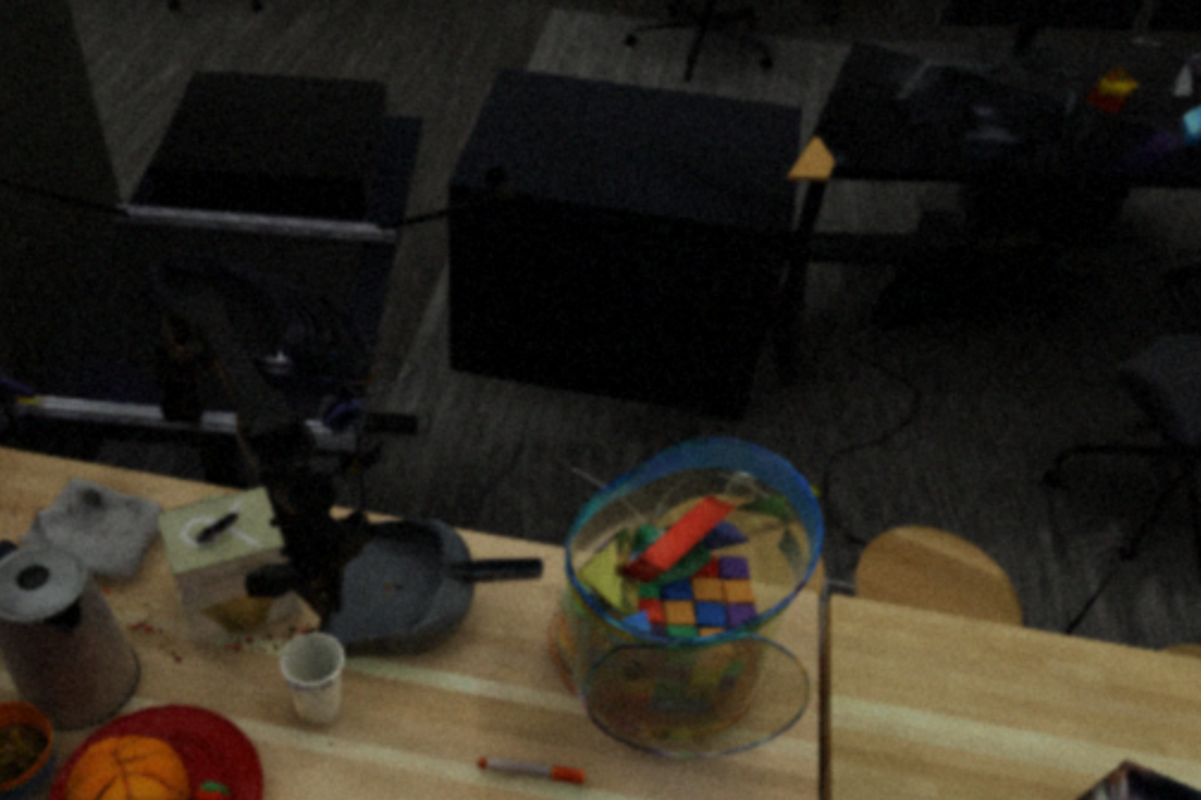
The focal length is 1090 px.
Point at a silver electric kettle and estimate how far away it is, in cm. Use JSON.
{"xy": [34, 638], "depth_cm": 128.0}
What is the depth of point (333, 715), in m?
1.426
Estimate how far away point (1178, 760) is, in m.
1.450
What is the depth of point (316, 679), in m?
1.447
